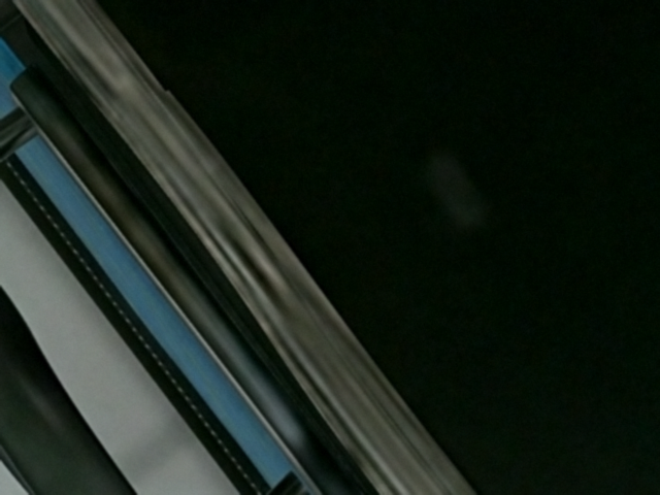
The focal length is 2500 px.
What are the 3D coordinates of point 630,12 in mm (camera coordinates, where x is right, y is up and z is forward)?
(73, 57, 609)

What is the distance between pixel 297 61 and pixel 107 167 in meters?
0.06

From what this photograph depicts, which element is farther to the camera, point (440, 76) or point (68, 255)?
point (68, 255)

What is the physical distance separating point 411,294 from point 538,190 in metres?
0.04

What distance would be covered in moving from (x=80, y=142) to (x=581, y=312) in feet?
0.43

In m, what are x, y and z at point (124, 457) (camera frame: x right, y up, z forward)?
(-0.065, -0.066, 0.787)

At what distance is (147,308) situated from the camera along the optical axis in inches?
27.65

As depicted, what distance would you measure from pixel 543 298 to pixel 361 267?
0.04m

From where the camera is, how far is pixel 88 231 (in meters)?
0.71

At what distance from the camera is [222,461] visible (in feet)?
2.42

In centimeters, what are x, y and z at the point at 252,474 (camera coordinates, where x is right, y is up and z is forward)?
(-2.3, -6.6, 72.6)

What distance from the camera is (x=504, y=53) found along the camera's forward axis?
1.993ft

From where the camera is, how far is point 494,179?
0.60 meters

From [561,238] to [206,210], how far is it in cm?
8.6

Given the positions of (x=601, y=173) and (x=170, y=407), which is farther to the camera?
(x=170, y=407)

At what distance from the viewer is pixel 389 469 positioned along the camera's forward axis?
0.59 meters

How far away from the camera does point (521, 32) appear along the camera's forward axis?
1.996ft

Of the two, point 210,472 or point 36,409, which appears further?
point 210,472

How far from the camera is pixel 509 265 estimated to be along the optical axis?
598 mm

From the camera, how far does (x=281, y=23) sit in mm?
610

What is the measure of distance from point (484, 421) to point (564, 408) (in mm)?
19
